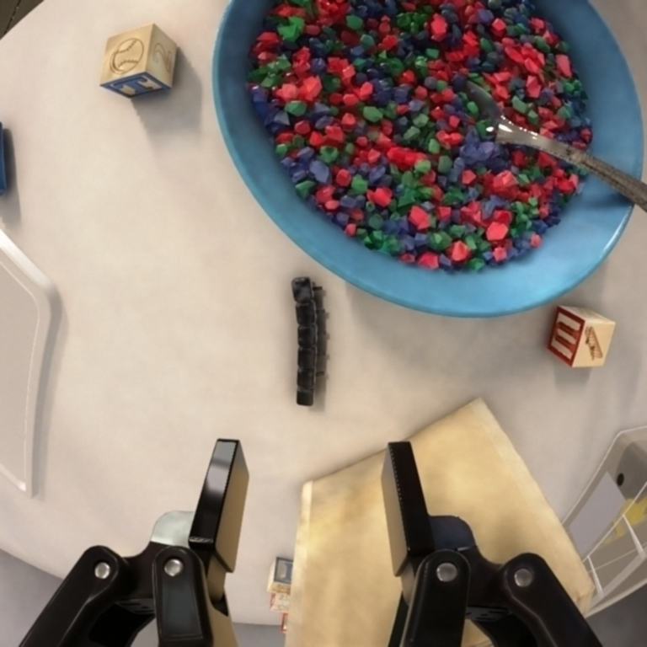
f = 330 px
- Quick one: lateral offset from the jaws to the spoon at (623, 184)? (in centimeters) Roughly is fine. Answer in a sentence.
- It comes to 12 centimeters to the right.
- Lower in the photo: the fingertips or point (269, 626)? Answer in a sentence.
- In the photo, point (269, 626) appears lower than the fingertips.
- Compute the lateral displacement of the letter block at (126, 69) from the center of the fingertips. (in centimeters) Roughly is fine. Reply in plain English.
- Roughly 9 centimeters to the left for the letter block at (126, 69).
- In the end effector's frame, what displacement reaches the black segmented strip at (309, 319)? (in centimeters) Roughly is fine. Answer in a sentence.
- Head 0 centimeters to the left, 1 centimeter up and 8 centimeters forward.
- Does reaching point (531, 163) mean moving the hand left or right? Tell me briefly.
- Should be right.
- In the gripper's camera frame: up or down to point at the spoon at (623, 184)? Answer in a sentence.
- Go up to aim at the spoon at (623, 184).
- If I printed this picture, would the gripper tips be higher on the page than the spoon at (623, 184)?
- No.
